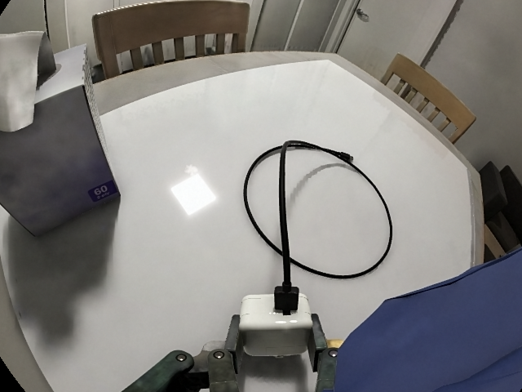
How much should the claw move across and up or down to aim at the black cable at [342, 155]? -> 0.104 m right, 0.135 m up
how far till the fingertips are even with the black cable at [342, 155] -> 0.193 m
